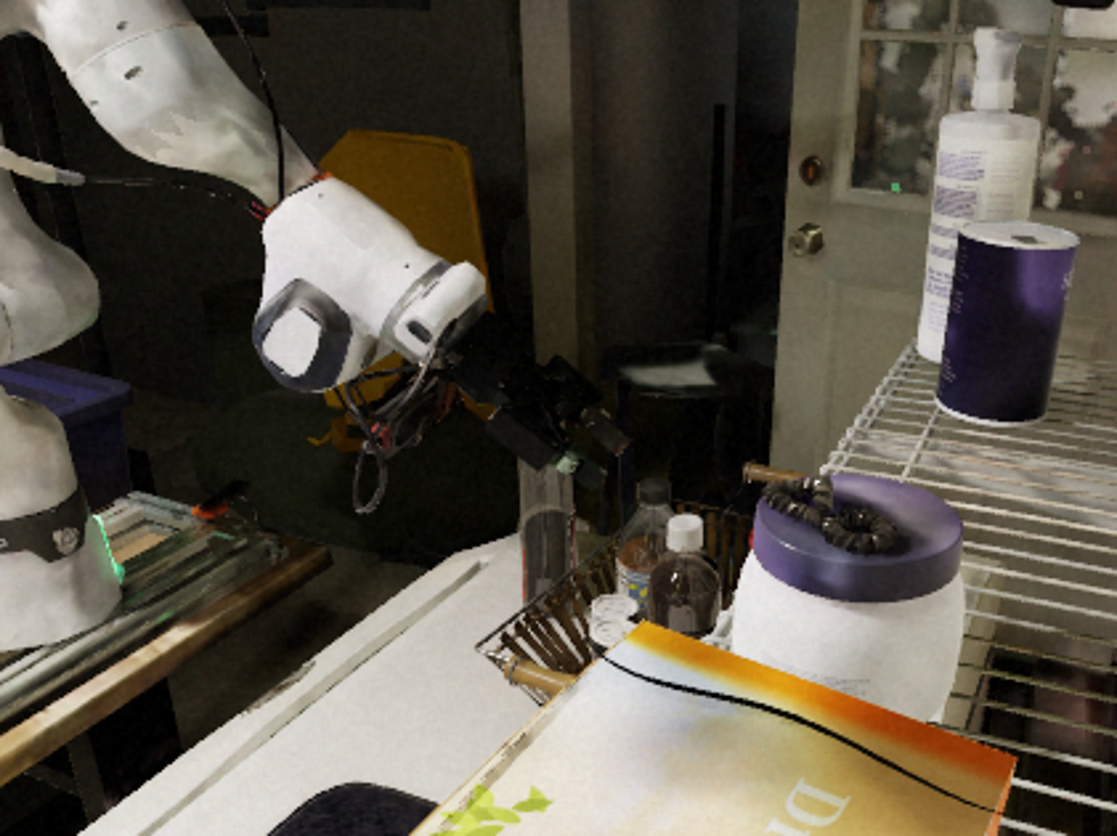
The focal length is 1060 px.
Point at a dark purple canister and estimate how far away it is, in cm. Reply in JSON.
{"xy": [998, 319], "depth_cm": 75.9}
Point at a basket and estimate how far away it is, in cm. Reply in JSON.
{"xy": [547, 686], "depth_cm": 76.3}
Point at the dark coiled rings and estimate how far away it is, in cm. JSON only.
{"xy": [834, 534], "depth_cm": 42.6}
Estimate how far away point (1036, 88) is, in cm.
195.4
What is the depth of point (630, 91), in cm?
263.5
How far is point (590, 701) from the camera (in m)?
0.26
